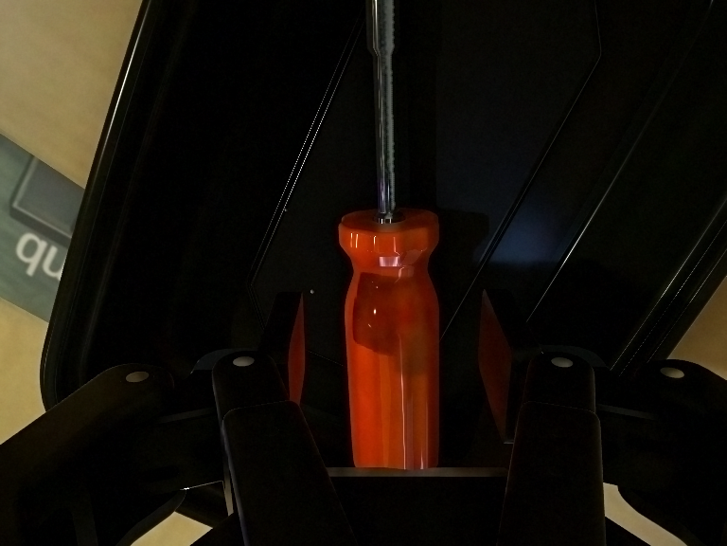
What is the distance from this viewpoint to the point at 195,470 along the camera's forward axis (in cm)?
11.6

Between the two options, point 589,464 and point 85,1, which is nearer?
point 589,464

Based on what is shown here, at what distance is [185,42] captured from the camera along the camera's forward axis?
14.8 centimetres

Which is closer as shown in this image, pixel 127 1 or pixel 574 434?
pixel 574 434

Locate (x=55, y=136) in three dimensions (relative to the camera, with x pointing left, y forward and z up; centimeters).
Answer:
(9.4, 19.4, 4.1)

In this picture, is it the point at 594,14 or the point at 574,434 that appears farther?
the point at 594,14

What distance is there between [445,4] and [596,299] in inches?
3.66

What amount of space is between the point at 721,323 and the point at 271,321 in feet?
0.50

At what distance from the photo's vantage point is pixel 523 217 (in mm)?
196

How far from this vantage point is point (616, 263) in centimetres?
18.2

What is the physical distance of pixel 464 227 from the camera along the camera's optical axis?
0.642 feet

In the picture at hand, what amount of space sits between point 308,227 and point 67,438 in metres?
0.11

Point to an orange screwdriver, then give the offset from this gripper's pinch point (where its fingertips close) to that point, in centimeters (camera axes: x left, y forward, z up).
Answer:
[386, 324], offset (0.1, 1.1, -0.1)

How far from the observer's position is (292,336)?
136 millimetres

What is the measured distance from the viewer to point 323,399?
0.726 ft

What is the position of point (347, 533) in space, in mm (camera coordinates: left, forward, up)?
(2, 73, -29)

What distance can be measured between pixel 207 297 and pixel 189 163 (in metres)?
0.05

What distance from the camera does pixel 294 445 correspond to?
0.09 metres
